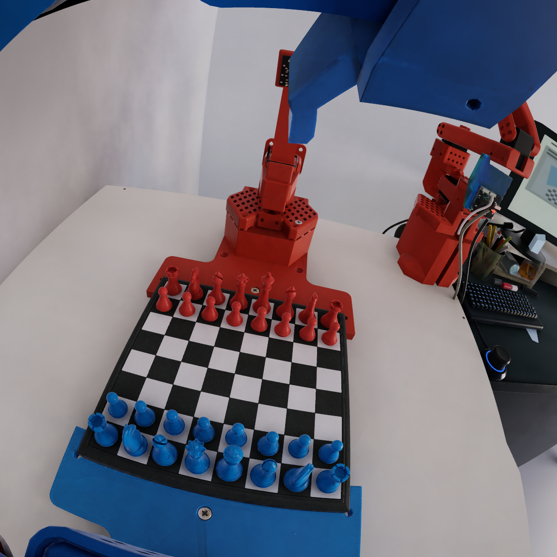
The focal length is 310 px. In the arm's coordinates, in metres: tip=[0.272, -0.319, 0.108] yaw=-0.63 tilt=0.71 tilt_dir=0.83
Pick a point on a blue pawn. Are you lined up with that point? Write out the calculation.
Blue pawn: pixel (239, 432)
Spot straight below the gripper: (206, 424)
Offset right in the picture: about 0.020 m
Offset up in the picture: about -0.004 m
Picture right, in the arm's axes = (cos(yaw), sin(yaw)) = (cos(-0.63), sin(-0.63)) = (0.808, -0.589)
Picture up, in the arm's axes = (-sin(yaw), cos(yaw)) = (0.589, 0.808)
Move = offset right * picture right + offset up * picture up = 0.020 * (0.808, -0.589) + (-0.004) * (0.589, 0.808) = (0.014, -0.015) m
Goal = tip + move = (0.272, -0.319) + (0.014, -0.015) = (0.286, -0.334) m
Distance to move = sqrt(0.014^2 + (-0.015)^2) = 0.021 m
Lined up (within 0.02 m)? 0.021 >= 0.02, so no
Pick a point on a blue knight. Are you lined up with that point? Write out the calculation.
Blue knight: pixel (293, 481)
Spot straight below the gripper: (206, 424)
Offset right in the picture: about 0.055 m
Offset up in the picture: about -0.033 m
Picture right, in the arm's axes = (cos(yaw), sin(yaw)) = (cos(-0.63), sin(-0.63)) = (0.808, -0.589)
Picture up, in the arm's axes = (-sin(yaw), cos(yaw)) = (0.589, 0.808)
Move = offset right * picture right + offset up * picture up = 0.055 * (0.808, -0.589) + (-0.033) * (0.589, 0.808) = (0.025, -0.059) m
Goal = tip + move = (0.272, -0.319) + (0.025, -0.059) = (0.297, -0.378) m
Distance to move = sqrt(0.025^2 + (-0.059)^2) = 0.064 m
Lined up (within 0.02 m)? 0.064 >= 0.02, so no
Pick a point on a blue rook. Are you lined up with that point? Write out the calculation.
Blue rook: pixel (107, 437)
Spot straight below the gripper: (206, 424)
Offset right in the picture: about -0.065 m
Offset up in the picture: about -0.016 m
Picture right, in the arm's axes = (cos(yaw), sin(yaw)) = (cos(-0.63), sin(-0.63)) = (0.808, -0.589)
Picture up, in the arm's axes = (-sin(yaw), cos(yaw)) = (0.589, 0.808)
Move = offset right * picture right + offset up * picture up = -0.065 * (0.808, -0.589) + (-0.016) * (0.589, 0.808) = (-0.062, 0.025) m
Goal = tip + move = (0.272, -0.319) + (-0.062, 0.025) = (0.210, -0.294) m
Distance to move = sqrt((-0.062)^2 + 0.025^2) = 0.067 m
Lined up (within 0.02 m)? 0.067 >= 0.02, so no
